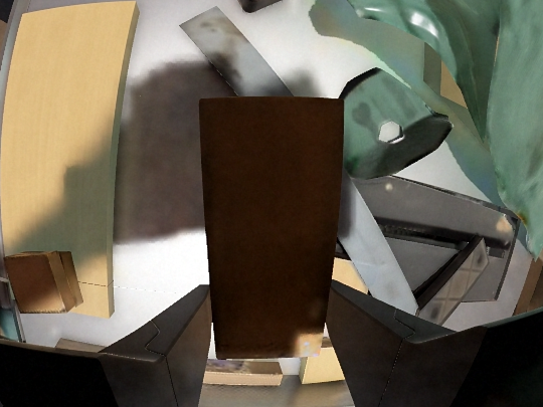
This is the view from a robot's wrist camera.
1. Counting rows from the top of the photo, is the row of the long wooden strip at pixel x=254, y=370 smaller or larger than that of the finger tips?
Larger
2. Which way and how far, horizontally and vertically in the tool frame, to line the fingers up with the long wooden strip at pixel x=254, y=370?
0.7 centimetres to the right and 13.8 centimetres down
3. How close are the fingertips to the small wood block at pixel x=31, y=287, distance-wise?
Roughly 17.1 centimetres
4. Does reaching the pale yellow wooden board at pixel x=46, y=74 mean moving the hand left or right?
Left
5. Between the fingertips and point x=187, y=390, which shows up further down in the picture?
Point x=187, y=390
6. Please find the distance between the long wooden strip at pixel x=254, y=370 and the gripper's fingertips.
Roughly 17.1 centimetres
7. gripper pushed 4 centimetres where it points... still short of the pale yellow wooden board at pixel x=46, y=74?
Yes
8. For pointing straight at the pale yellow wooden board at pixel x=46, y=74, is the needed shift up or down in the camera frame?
Up
